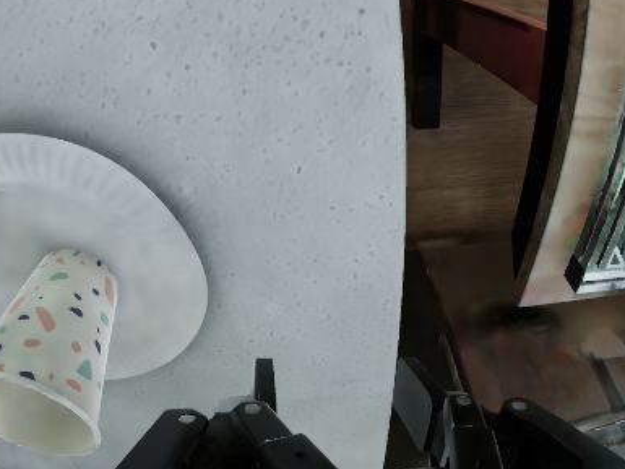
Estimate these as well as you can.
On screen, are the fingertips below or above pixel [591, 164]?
below
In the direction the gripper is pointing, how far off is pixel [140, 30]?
approx. 4.3 cm
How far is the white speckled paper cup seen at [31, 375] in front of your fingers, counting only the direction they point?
approx. 1.6 cm
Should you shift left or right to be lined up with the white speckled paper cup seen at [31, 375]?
left
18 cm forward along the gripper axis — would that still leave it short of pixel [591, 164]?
yes
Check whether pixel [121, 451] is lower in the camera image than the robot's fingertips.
yes
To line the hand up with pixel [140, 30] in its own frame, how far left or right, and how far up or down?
8.3 cm left; 15.2 cm up
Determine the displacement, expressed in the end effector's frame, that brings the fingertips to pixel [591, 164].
35.4 cm right; 12.3 cm up; 22.6 cm forward
